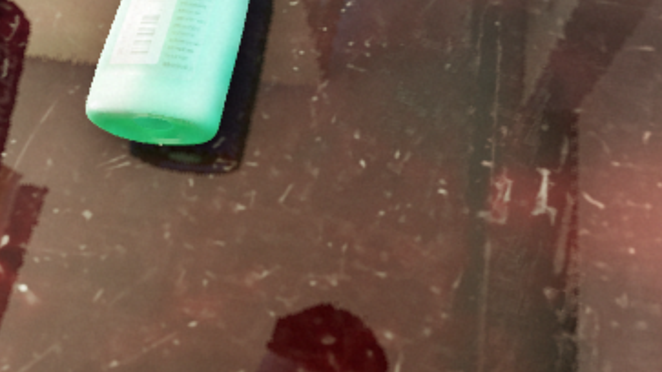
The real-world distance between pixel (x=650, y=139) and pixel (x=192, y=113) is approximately 13 centimeters.
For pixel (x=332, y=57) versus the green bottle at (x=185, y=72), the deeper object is pixel (x=332, y=57).
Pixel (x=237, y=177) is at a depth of 15 centimeters.
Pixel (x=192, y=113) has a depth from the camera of 14 centimeters.
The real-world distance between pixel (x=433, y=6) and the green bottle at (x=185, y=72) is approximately 9 centimeters.
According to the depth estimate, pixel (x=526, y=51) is 15 centimeters from the camera.
